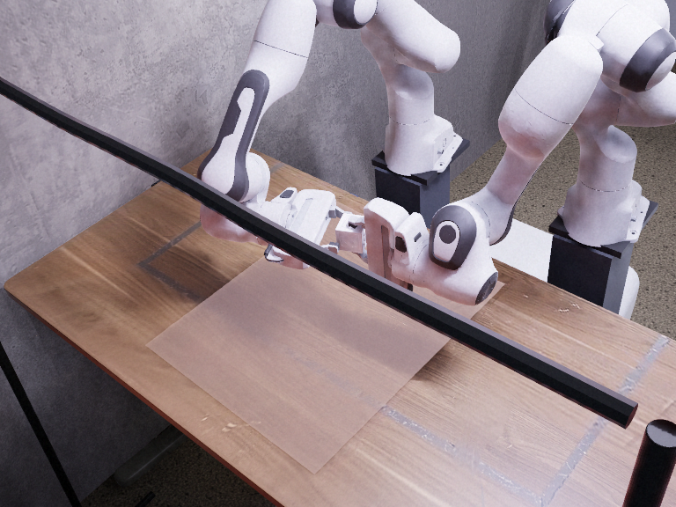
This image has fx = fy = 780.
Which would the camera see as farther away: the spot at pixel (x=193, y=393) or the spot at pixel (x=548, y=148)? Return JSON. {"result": "spot at pixel (x=193, y=393)"}
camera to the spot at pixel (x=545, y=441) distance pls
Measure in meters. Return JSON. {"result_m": 1.37}
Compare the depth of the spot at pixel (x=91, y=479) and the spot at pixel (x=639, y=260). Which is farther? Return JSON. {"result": "spot at pixel (x=639, y=260)"}
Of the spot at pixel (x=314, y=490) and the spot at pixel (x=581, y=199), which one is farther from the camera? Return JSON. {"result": "spot at pixel (x=581, y=199)"}
